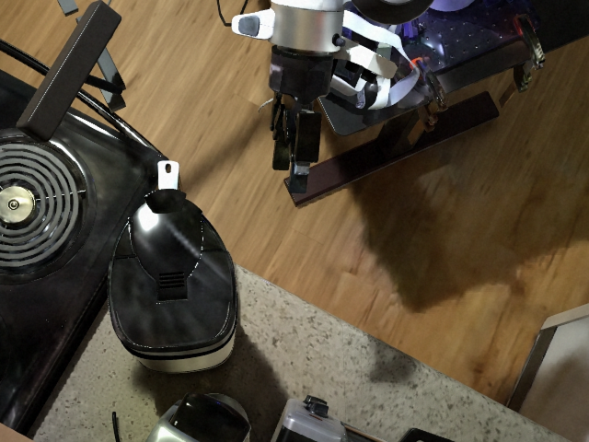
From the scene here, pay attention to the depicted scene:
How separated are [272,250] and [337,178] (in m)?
0.25

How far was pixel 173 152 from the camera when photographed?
234.0 cm

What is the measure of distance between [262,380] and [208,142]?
1.09 metres

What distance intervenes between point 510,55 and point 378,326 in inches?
34.27

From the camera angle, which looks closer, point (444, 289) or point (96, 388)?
point (96, 388)

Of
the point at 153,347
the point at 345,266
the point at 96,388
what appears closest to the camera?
the point at 153,347

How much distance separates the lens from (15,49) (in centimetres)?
148.7

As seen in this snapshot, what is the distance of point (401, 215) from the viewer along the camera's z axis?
2.35 m

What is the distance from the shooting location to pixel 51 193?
53.43 inches

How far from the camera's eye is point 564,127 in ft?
7.99

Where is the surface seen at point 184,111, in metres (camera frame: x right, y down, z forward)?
(-0.291, -0.288, 2.368)

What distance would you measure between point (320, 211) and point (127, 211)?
1.02 metres

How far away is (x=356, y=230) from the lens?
7.637 ft

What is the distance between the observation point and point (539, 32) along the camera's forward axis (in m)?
1.66

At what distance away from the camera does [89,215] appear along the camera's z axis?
1.36m

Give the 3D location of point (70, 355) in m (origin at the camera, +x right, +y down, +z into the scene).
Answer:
(-0.352, 0.212, 1.412)

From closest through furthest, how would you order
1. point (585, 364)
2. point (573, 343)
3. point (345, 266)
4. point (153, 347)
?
point (153, 347) < point (585, 364) < point (573, 343) < point (345, 266)

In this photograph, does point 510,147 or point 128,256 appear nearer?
point 128,256

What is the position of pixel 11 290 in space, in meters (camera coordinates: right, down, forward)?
(-0.419, 0.103, 1.333)

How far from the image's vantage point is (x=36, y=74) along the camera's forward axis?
236.2cm

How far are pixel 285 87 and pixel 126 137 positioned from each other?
422 millimetres

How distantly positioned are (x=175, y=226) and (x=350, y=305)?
123.4 centimetres
